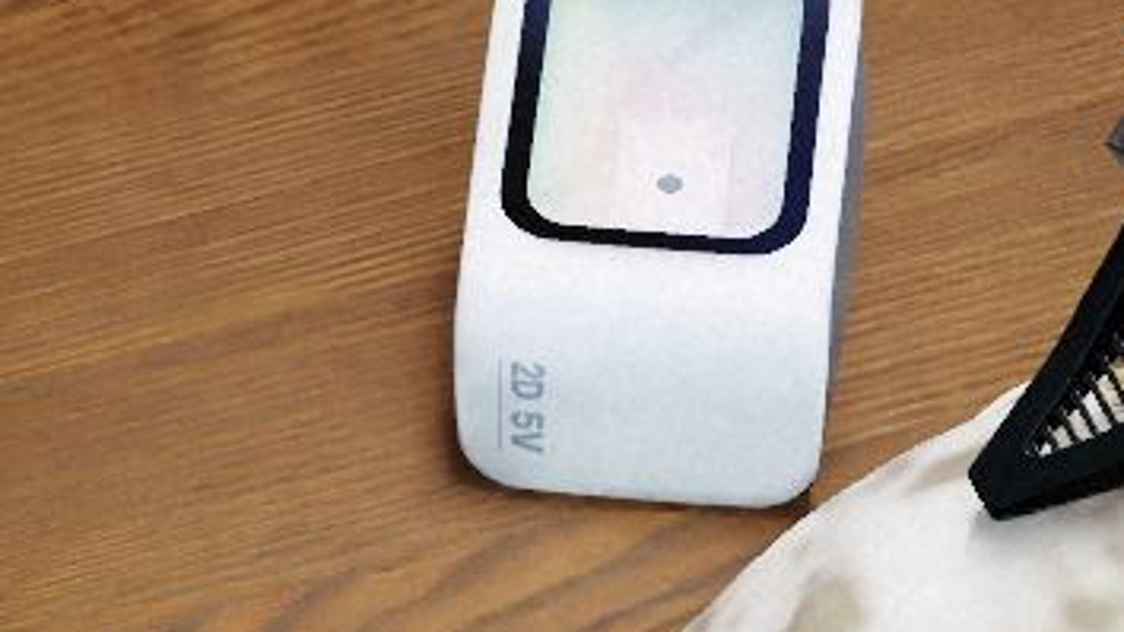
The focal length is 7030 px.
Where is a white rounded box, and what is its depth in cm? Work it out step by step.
Position in the image: (715, 103)
Edge pixels: (470, 194), (857, 232)
Size in the image = sqrt((857 - 470)**2 + (232 - 194)**2) = 389 px
Physical size ~ 9.4 cm
Distance = focal length * physical size / size in the image = 7030 * 9.4 / 389 = 169.9 cm
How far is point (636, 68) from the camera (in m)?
1.717
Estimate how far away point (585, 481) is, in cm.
169.2
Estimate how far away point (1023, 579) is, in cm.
157.2
